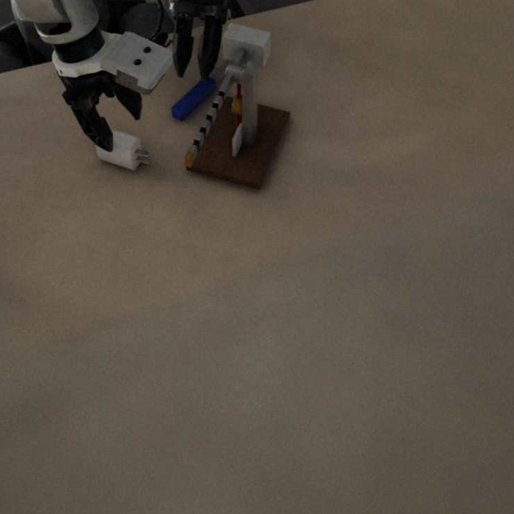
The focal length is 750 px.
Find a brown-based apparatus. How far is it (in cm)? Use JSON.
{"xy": [233, 127], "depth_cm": 90.2}
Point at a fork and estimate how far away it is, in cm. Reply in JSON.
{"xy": [188, 104], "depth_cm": 91.6}
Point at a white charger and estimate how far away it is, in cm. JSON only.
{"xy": [130, 150], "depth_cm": 83.6}
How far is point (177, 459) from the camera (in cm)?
66.4
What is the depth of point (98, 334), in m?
0.73
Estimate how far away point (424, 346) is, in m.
0.75
